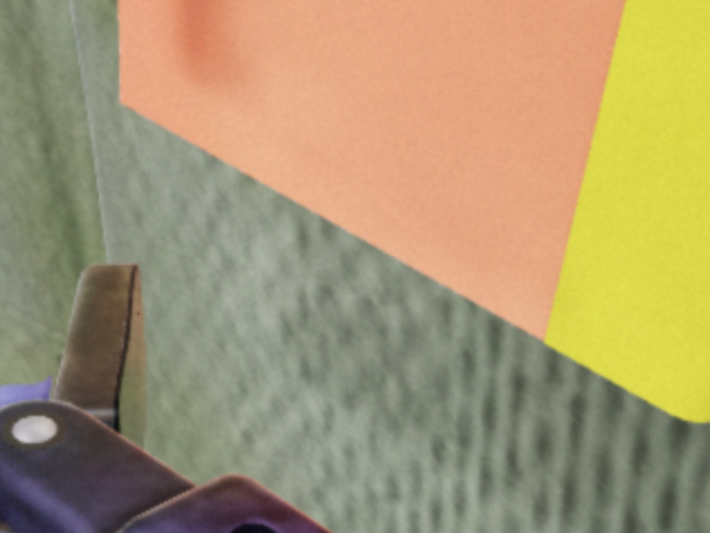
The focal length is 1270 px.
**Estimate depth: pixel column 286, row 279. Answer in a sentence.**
From the lens, pixel column 286, row 279 is about 43.5 cm away.

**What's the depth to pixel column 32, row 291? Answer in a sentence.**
Pixel column 32, row 291 is at a depth of 60.9 cm.

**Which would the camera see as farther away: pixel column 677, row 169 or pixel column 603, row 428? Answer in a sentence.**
When pixel column 677, row 169 and pixel column 603, row 428 are compared by camera distance, the farther is pixel column 603, row 428.

